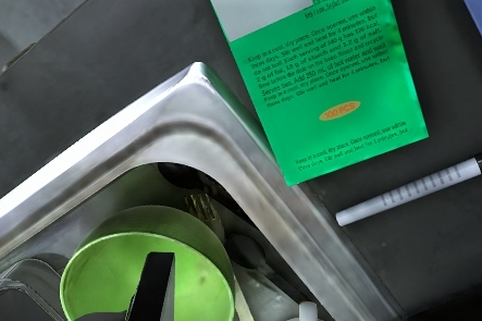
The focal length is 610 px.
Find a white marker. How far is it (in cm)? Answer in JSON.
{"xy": [445, 176], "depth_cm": 35.2}
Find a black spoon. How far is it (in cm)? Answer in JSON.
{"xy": [247, 254], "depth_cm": 55.6}
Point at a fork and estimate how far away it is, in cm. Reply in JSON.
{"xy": [213, 226], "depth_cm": 54.6}
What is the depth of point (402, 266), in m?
0.40
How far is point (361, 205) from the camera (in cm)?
37.1
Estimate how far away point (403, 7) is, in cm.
31.6
